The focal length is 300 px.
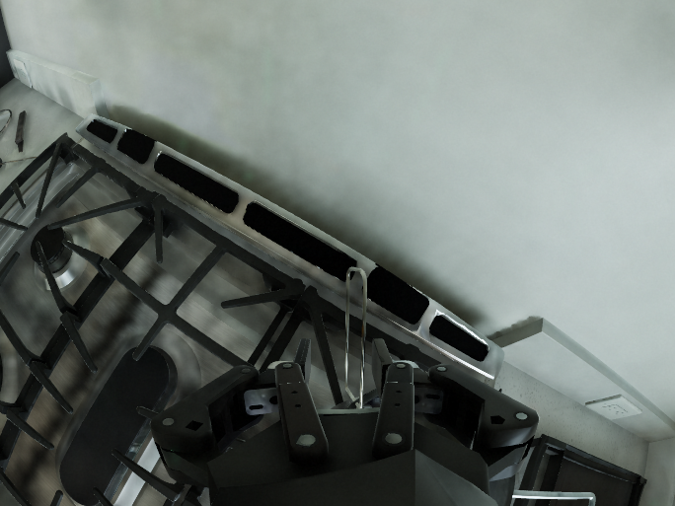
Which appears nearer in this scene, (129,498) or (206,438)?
(206,438)

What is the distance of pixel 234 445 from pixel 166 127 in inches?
16.26

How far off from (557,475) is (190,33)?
731mm

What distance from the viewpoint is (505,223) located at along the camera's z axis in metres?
0.25

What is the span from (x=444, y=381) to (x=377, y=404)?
0.18 m

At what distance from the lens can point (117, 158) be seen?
0.33 m

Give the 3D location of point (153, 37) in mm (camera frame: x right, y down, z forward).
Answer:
(-215, -254, 242)

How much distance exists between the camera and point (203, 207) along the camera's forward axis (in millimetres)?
320

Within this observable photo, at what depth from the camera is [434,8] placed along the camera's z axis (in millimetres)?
145

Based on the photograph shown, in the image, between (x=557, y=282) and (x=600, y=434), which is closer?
(x=557, y=282)

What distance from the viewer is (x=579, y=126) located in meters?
0.15

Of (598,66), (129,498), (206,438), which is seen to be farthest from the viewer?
(129,498)

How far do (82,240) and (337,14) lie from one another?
0.43 metres

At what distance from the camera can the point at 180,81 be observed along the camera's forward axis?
0.932ft

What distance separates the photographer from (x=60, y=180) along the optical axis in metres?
0.35

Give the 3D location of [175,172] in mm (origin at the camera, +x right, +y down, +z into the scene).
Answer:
(-198, -100, 322)

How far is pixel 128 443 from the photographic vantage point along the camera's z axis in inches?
8.51

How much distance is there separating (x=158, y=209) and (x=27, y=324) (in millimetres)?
276

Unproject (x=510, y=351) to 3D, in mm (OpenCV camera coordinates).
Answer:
(243, 137, 358)

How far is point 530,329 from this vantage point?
321mm

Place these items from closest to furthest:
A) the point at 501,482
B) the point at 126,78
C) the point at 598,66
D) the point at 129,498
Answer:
the point at 598,66
the point at 501,482
the point at 129,498
the point at 126,78

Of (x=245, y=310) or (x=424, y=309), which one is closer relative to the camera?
(x=424, y=309)

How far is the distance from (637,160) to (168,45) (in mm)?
461
